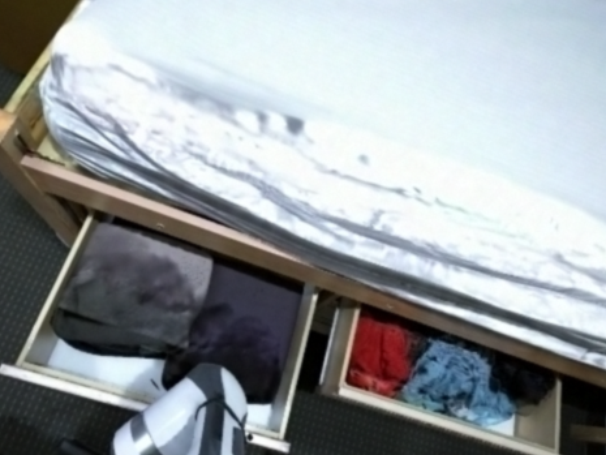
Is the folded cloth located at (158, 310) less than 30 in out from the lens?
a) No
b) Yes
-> a) No
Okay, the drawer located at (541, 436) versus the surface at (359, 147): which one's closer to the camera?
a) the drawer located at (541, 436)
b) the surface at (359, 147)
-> b) the surface at (359, 147)
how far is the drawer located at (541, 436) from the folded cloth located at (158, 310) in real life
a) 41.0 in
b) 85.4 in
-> a) 41.0 in
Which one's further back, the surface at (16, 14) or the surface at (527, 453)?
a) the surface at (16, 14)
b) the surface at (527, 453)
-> a) the surface at (16, 14)
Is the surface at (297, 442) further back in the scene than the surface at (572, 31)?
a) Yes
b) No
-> a) Yes
